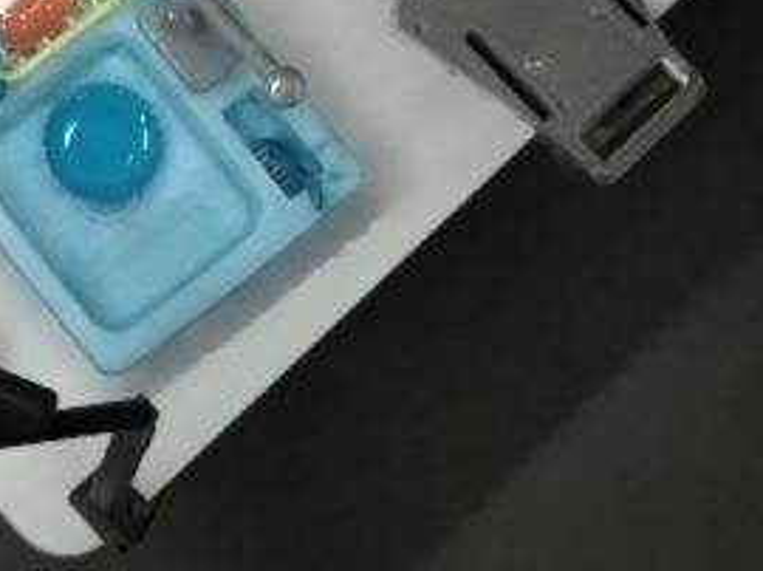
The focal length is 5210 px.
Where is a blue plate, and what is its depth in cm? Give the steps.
Position in the image: (91, 122)
Edges: (43, 142), (163, 142)
Span in the image = 163 - 43 = 120 px
Physical span ≈ 9.7 cm
Distance = focal length × physical span / span in the image = 5210 × 9.7 / 120 = 421.1 cm
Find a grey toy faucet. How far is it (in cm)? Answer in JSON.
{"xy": [187, 49], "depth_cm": 414.8}
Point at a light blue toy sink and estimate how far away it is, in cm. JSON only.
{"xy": [128, 267], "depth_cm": 418.7}
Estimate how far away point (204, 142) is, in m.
4.200
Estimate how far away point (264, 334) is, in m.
4.217
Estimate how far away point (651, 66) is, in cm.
424.9
